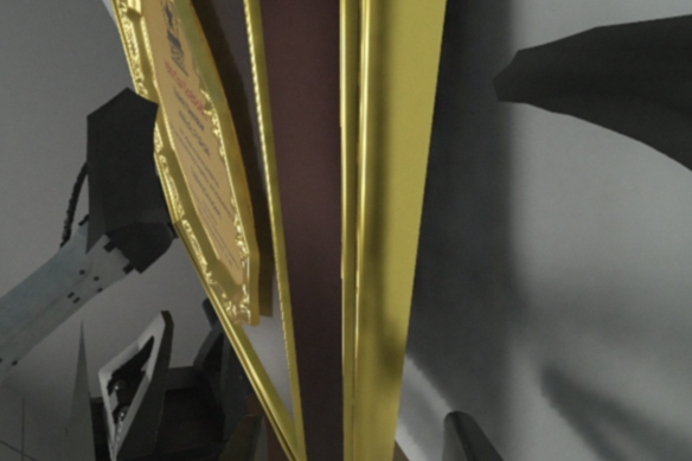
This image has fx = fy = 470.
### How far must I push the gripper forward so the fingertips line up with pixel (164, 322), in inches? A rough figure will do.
Moving straight along its axis, the tool tip reaches the level of pixel (164, 322) after 5 in.

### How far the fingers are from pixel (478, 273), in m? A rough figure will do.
The straight-line distance between the gripper tips and pixel (478, 273) is 0.05 m.

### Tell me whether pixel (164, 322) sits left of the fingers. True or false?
true

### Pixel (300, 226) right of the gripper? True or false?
false

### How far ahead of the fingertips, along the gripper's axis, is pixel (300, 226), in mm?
The approach depth from the fingertips to pixel (300, 226) is about 16 mm.

